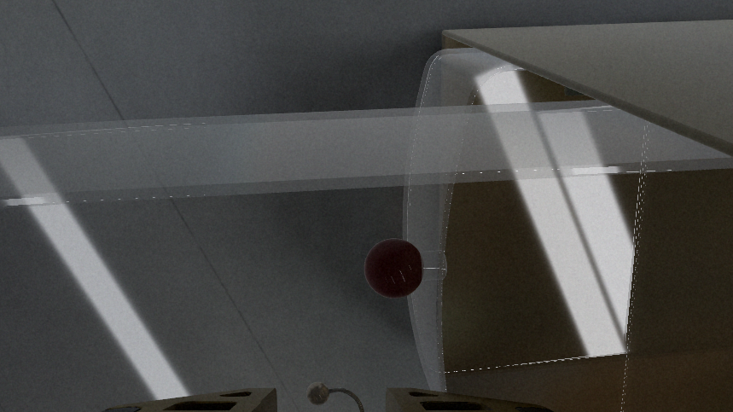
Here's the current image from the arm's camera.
**Question:** distance from camera to the small curved hook at pixel 317,397 (cm)? Round it. Digits only.
**Answer:** 16

**Question:** So how far away from us is point 688,101 in this picture (cm)? Round it. Digits only.
**Answer:** 12

**Question:** how much further is point 667,36 than point 603,51 from the cam
Measure in cm. Round it. Digits only.
**Answer:** 3

**Question:** So how far away from us is point 589,92 in this picture (cm)? Round it. Digits only.
**Answer:** 14

**Question:** Give me the direct distance from point 667,36 to the small curved hook at pixel 317,397. Measure in cm. Round it. Digits only.
**Answer:** 13

